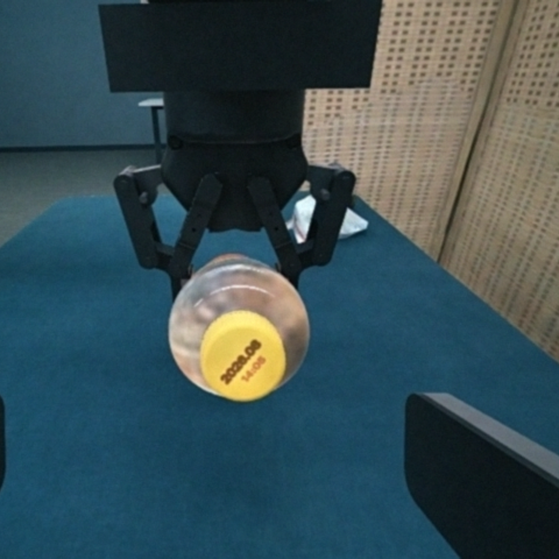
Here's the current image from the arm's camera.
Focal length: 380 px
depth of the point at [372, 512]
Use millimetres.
248 millimetres
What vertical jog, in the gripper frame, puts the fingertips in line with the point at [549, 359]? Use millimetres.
55 millimetres down
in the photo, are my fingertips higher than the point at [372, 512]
yes
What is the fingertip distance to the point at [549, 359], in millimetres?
441 millimetres
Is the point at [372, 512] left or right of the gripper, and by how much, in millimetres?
102 millimetres right
